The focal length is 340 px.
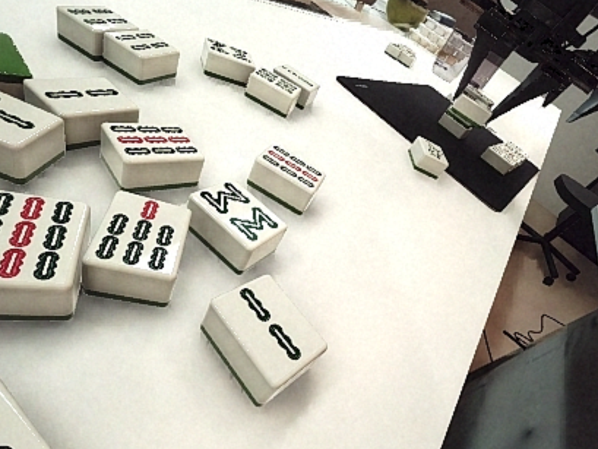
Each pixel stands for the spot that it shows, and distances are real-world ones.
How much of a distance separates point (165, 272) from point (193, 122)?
0.533 ft

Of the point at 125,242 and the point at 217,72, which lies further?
the point at 217,72

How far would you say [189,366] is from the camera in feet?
0.443

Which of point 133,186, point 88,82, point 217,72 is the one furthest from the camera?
point 217,72

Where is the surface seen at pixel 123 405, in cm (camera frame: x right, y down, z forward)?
(-6.0, 6.4, 11.7)

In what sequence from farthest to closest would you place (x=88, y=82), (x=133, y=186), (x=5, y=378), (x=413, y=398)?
(x=88, y=82) > (x=133, y=186) > (x=413, y=398) > (x=5, y=378)

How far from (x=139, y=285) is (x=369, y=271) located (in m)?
0.141

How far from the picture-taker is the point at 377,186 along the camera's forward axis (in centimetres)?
31.8

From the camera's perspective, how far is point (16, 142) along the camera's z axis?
0.154m

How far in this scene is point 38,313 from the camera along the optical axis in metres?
0.123

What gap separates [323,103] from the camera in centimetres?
41.2

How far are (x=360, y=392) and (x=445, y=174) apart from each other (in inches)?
13.09

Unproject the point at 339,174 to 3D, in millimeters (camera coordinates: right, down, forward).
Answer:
(38, -42, 303)

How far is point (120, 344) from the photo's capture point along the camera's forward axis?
0.131 m

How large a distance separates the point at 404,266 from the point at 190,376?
0.166 metres

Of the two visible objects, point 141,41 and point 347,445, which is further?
point 141,41

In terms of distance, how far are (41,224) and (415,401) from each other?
0.595 ft

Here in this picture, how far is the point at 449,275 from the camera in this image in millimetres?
260

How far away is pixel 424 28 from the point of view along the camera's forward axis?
3.823ft

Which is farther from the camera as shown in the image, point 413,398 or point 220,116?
point 220,116

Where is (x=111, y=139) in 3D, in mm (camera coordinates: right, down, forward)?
(-93, -41, 181)

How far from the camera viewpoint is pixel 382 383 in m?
0.164
